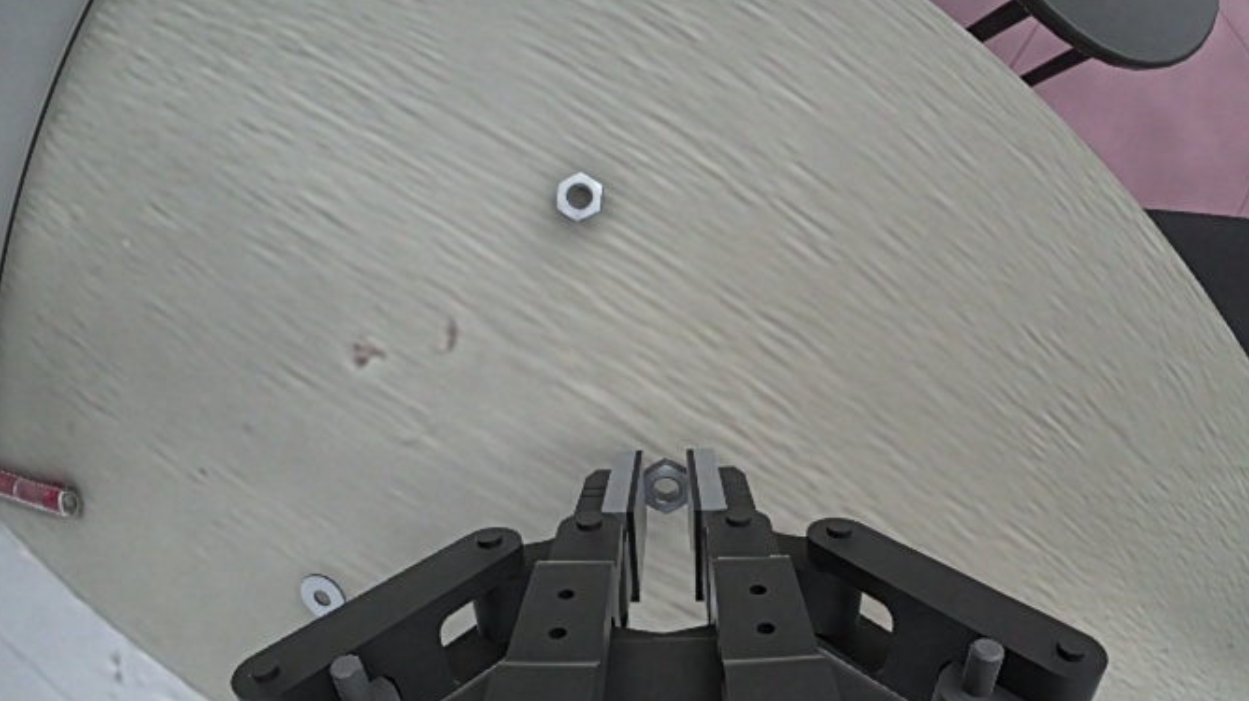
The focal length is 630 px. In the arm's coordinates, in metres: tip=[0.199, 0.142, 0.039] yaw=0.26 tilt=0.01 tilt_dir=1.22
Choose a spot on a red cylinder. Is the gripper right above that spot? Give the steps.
Red cylinder: pixel (4, 485)
Where the gripper would land: (665, 442)
Error right in the image ~ -0.332 m
Error up in the image ~ -0.010 m
Image right, in the arm's axes = (cos(yaw), sin(yaw)) = (cos(0.26), sin(0.26)) = (0.966, 0.257)
Image up, in the arm's axes = (-sin(yaw), cos(yaw)) = (-0.257, 0.966)
Move = error right * image right + error up * image up = -0.332 * (0.966, 0.257) + (-0.010) * (-0.257, 0.966) = (-0.318, -0.095) m
Target = tip + move = (0.199, 0.142) + (-0.318, -0.095) = (-0.119, 0.047) m
Distance to move = sqrt((-0.318)**2 + (-0.095)**2) = 0.332 m
Lined up (within 0.02 m)? 0.332 >= 0.02, so no
